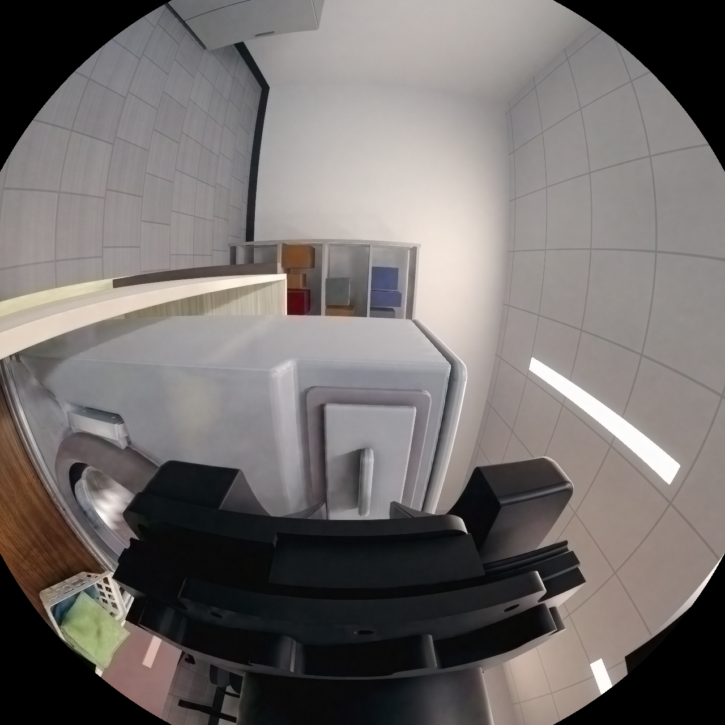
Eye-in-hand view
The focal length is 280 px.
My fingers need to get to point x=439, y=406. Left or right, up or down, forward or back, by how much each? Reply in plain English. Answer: Go 4.7 cm to the right, 5.1 cm up and 2.8 cm forward.
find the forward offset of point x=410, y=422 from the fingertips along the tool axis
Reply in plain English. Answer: 2.0 cm or so.
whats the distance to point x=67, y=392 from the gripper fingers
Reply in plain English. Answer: About 23.8 cm straight-line.
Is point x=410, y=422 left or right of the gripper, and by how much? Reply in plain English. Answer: Estimate: 2.9 cm to the right.
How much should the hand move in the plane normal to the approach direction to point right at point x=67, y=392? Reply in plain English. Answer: To line the gripper up with point x=67, y=392 in its own frame, it should move 23.0 cm to the left and 5.9 cm up.
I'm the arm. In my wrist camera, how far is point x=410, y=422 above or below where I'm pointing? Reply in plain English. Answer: Offset is 4.5 cm up.
